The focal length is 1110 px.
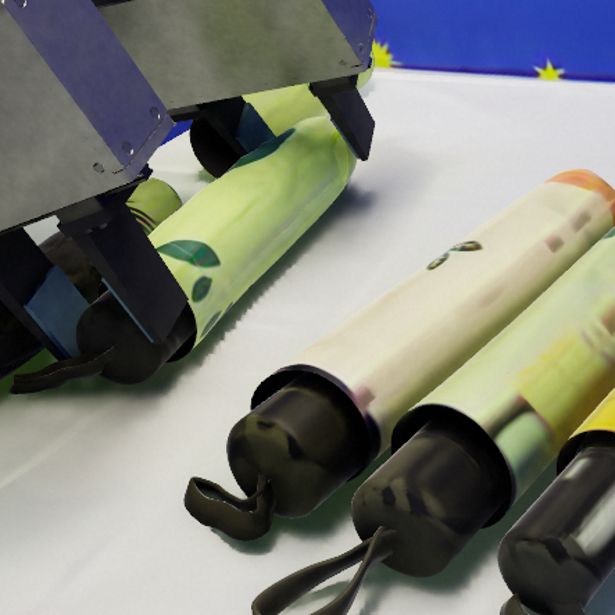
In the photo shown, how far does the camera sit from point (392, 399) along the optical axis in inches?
16.61

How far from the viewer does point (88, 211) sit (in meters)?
0.458

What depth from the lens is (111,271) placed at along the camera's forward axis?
48.2cm

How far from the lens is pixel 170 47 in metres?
0.608

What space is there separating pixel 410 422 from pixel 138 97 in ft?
0.552

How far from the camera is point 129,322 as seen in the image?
0.504 metres

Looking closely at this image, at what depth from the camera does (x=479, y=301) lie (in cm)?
46.5

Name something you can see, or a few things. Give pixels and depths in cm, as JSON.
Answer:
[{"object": "pale green umbrella", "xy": [431, 479], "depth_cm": 38.2}, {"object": "yellow umbrella", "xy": [604, 525], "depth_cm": 35.8}, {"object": "cream umbrella", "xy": [301, 467], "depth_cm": 40.6}]

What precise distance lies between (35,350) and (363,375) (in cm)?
19.8

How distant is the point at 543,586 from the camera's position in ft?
1.155

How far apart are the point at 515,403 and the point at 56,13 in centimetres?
22.4

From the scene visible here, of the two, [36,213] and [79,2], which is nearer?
[79,2]

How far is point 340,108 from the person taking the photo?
638mm

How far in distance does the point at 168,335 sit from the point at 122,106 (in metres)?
0.118

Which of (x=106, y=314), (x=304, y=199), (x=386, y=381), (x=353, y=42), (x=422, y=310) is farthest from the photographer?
(x=304, y=199)

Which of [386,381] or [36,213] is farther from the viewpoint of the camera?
[36,213]

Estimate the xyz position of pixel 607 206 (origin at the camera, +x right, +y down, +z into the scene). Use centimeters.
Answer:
(15.2, -5.1, 55.1)

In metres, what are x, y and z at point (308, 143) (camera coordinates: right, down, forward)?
(0.001, -0.097, 0.658)
